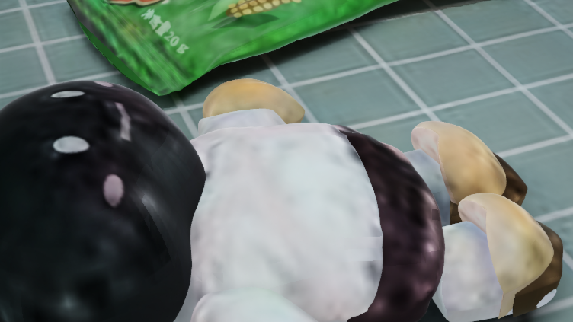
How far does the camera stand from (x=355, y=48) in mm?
434

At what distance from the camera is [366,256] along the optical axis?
0.864 feet

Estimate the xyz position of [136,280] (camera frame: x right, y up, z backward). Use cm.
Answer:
(-4.0, -3.2, -24.4)

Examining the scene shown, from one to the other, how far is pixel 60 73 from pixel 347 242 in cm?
20.4

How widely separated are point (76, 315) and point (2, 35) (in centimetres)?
24.1

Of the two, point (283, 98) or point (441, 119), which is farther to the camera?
point (441, 119)

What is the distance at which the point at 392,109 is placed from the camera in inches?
15.49

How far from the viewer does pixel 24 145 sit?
0.804 ft

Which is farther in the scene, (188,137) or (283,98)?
(188,137)

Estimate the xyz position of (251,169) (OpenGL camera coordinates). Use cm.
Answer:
(-1.0, -0.3, -27.5)

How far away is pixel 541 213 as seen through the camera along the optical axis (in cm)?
34.0

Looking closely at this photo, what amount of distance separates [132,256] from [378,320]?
0.075m

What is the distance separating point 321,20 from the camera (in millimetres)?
421

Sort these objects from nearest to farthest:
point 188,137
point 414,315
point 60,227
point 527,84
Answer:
point 60,227 → point 414,315 → point 188,137 → point 527,84

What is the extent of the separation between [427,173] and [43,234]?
0.435ft

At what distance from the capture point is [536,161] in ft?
1.198

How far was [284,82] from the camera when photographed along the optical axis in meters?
0.410

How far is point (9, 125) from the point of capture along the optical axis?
0.253 m

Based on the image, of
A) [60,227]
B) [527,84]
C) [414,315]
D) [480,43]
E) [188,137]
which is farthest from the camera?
[480,43]

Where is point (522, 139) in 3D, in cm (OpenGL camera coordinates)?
(9.6, 0.9, -37.7)

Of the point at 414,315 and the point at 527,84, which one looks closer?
the point at 414,315

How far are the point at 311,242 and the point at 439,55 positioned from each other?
0.633 feet

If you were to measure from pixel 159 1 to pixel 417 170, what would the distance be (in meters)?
0.179
